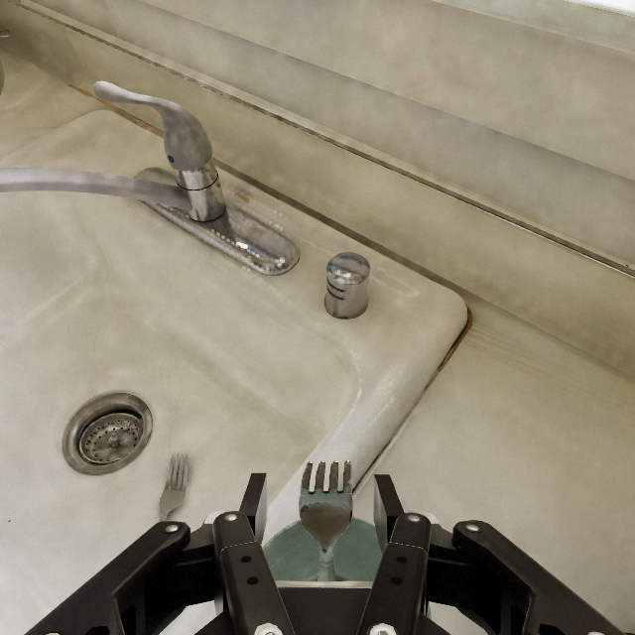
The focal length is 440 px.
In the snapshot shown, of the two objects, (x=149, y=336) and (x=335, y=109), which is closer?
(x=335, y=109)

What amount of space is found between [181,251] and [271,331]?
0.15m

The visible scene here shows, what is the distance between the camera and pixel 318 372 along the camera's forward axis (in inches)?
18.52

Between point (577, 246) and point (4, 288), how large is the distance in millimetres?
716

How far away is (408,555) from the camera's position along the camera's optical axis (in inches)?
4.77

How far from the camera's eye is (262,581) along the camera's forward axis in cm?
11.0

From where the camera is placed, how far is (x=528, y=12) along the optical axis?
27.7cm

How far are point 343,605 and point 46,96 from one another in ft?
2.82

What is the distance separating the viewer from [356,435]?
0.36 m

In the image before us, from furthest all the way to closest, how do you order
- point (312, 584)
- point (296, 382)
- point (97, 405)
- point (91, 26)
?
point (91, 26)
point (97, 405)
point (296, 382)
point (312, 584)

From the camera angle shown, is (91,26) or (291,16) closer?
(291,16)

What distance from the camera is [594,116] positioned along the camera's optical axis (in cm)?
30.3

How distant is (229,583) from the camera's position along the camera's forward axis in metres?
0.11

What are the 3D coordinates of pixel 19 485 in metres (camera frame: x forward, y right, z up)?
(0.532, -0.364, -0.205)

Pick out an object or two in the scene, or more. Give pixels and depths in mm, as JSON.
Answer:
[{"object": "chrome air gap cap", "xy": [345, 272], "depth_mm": 402}, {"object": "fork", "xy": [317, 515], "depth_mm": 215}, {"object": "sink drain strainer", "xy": [108, 440], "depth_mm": 590}, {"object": "sink faucet", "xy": [264, 251], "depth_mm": 473}, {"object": "faucet handle", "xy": [185, 148], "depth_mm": 422}, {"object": "faucet spout", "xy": [49, 183], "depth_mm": 368}]

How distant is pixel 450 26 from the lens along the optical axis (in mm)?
322

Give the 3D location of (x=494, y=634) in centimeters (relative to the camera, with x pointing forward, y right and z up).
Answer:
(12.6, 5.1, -9.2)

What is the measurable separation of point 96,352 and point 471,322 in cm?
52.1
